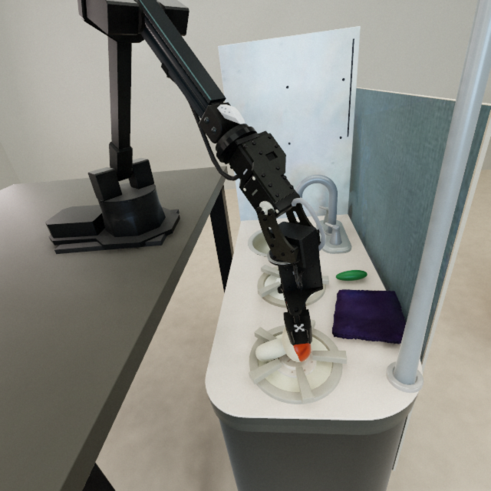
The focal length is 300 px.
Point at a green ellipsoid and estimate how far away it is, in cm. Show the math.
Location: (356, 274)
Endpoints: (336, 275), (367, 275)
Apparent size = 367 - 336 = 31 px
Physical size ≈ 5.5 cm
Depth = focal length × physical size / apparent size = 300 × 5.5 / 31 = 53.2 cm
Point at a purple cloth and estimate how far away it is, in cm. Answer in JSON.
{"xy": [373, 314], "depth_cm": 46.0}
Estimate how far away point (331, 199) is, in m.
0.666
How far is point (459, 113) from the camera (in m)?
0.228
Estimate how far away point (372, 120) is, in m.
0.562
